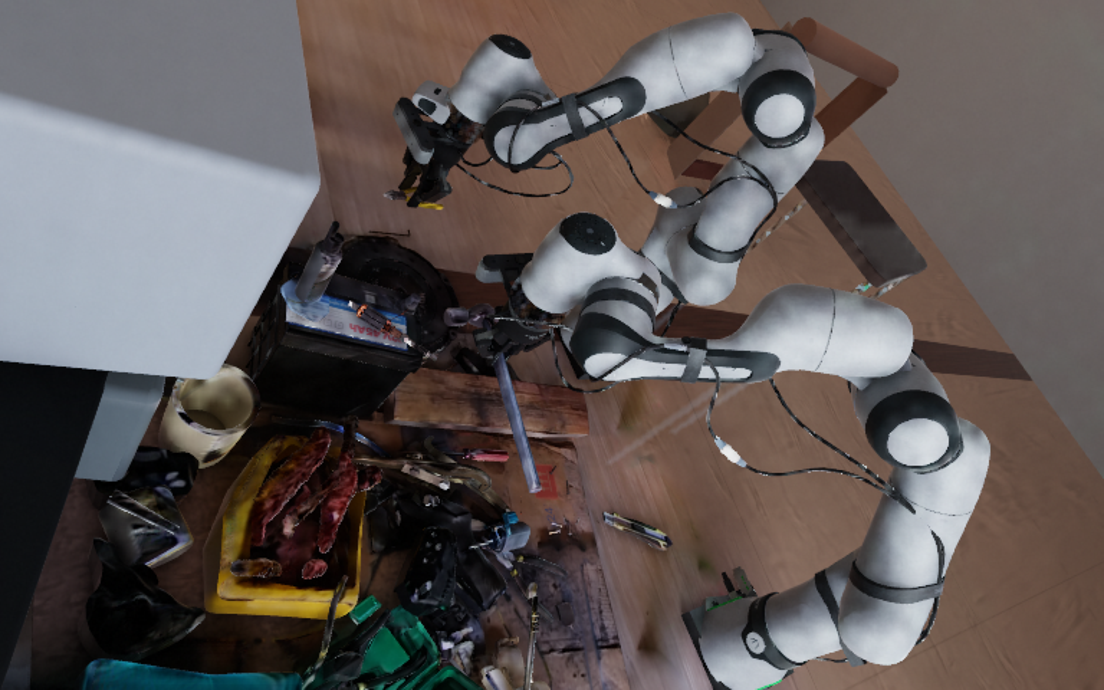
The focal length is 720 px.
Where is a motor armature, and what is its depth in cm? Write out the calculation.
Position in the image: (362, 315)
Endpoints: (349, 303), (436, 358)
Size in pixels = √((436 - 349)² + (358 - 303)²) = 103 px
True size ≈ 14.0 cm
Distance = focal length · true size / size in pixels = 720 · 14.0 / 103 = 97.9 cm
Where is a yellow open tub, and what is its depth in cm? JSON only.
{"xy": [229, 534], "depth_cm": 81.9}
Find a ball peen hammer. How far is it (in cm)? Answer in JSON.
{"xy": [534, 483], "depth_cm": 108.0}
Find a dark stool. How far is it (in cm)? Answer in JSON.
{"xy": [827, 184], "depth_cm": 162.0}
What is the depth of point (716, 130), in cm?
219.4
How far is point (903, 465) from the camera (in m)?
0.88
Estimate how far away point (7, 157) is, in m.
0.36
